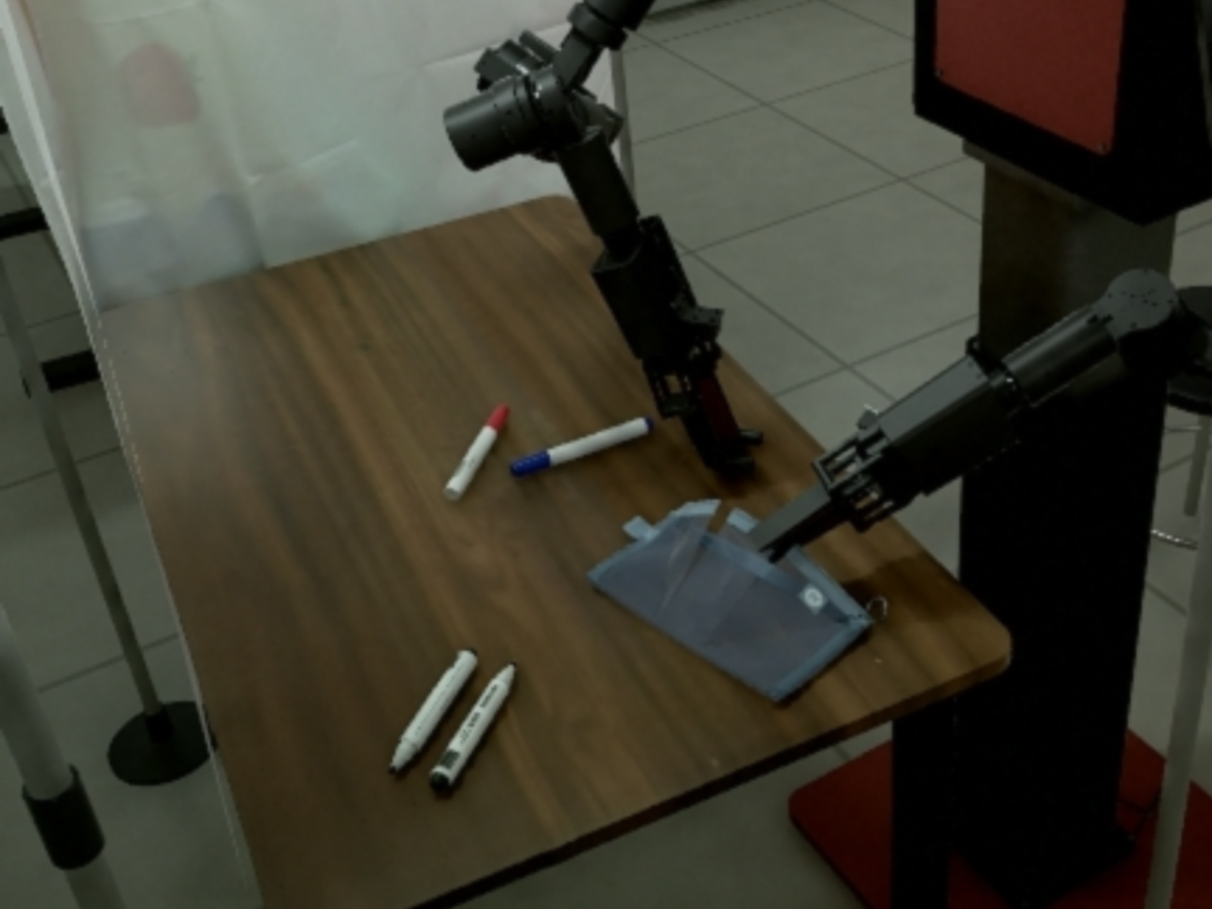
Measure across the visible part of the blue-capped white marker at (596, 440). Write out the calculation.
Physical size ~ 11.1 cm
Endpoints: (549, 457), (653, 422)
Apparent size = sqrt((653 - 549)**2 + (457 - 422)**2) = 110 px
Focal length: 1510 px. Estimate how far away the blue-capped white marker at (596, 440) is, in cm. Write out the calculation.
Depth = focal length * physical size / apparent size = 1510 * 11.1 / 110 = 152.4 cm
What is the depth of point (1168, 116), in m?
1.24
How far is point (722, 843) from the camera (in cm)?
201.0
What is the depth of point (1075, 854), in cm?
188.3
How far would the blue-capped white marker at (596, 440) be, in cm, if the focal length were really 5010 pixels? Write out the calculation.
Depth = focal length * physical size / apparent size = 5010 * 11.1 / 110 = 505.6 cm
